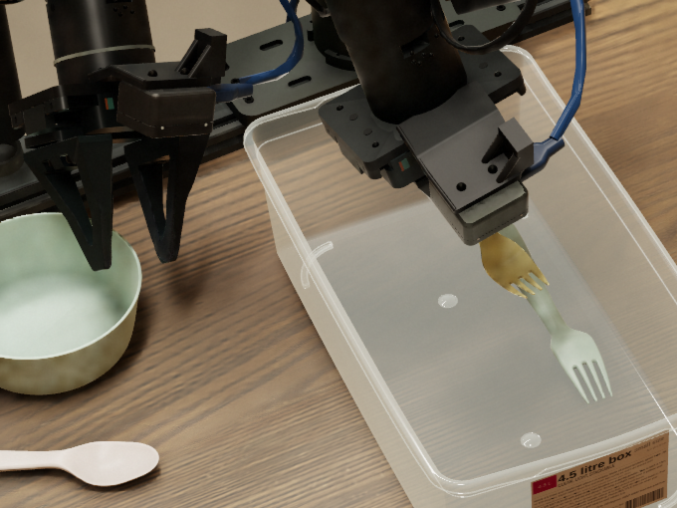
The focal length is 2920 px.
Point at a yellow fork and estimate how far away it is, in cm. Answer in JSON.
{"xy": [514, 259], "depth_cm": 165.4}
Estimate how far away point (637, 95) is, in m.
1.858
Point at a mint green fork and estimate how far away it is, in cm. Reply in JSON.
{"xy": [570, 352], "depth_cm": 168.3}
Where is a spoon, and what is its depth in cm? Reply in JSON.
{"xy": [89, 460], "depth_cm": 164.6}
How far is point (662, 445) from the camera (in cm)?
155.4
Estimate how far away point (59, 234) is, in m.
1.728
